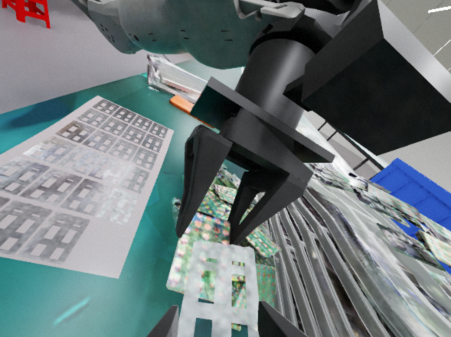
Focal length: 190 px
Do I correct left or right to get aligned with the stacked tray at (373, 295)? right
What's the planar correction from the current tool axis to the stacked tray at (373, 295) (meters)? right 0.148, down 0.056
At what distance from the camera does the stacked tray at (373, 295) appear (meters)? 0.172
